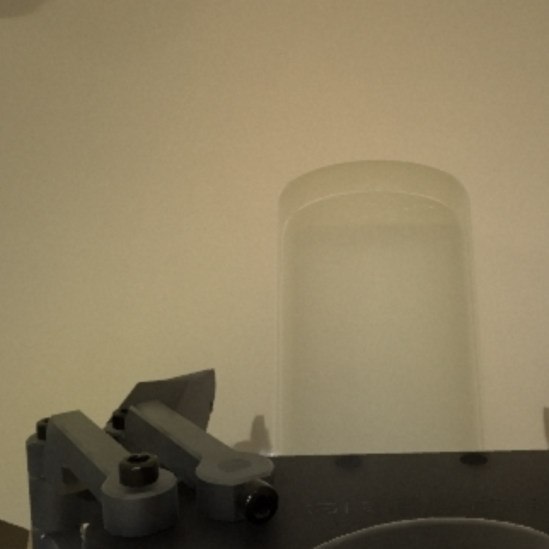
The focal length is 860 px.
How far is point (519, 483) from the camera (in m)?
0.13
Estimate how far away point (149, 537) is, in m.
0.11
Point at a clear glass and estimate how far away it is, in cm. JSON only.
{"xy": [350, 302], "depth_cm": 23.5}
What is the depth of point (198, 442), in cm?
13.0
